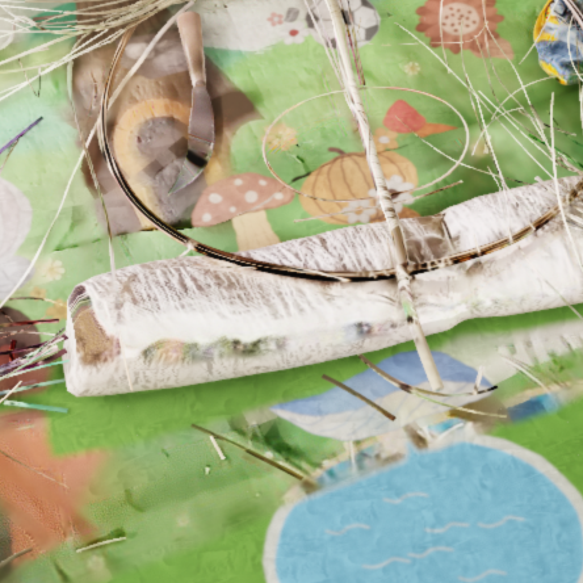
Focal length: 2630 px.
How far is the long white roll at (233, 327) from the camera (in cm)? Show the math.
Physical span ~ 12.3 cm
Edges: (222, 260), (241, 376)
Apparent span = sqrt((241 - 222)**2 + (376 - 260)**2) = 118 px
Distance = focal length * physical span / apparent span = 2630 * 12.3 / 118 = 274.1 cm
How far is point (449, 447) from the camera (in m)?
2.65
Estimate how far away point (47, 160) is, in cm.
284.7
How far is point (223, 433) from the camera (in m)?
2.66
